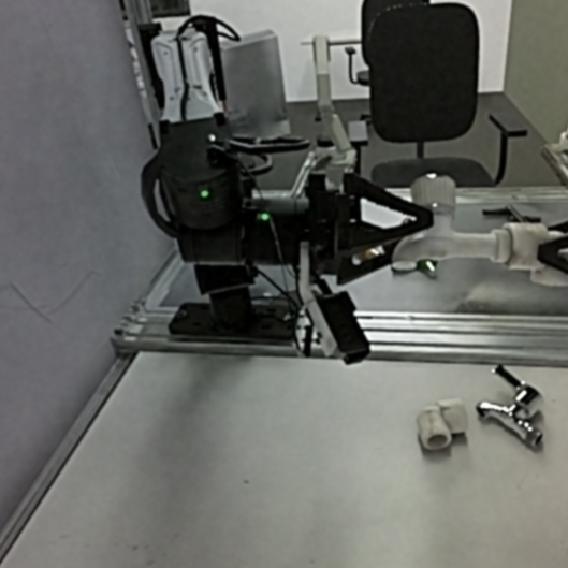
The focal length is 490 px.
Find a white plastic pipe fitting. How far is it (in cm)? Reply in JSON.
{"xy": [434, 420], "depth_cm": 57.0}
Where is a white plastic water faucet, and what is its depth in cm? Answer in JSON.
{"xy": [443, 198], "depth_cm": 41.4}
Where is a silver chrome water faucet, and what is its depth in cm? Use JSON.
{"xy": [514, 416], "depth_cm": 58.3}
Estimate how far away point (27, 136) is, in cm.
59.5
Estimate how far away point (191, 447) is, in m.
0.60
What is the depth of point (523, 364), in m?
0.69
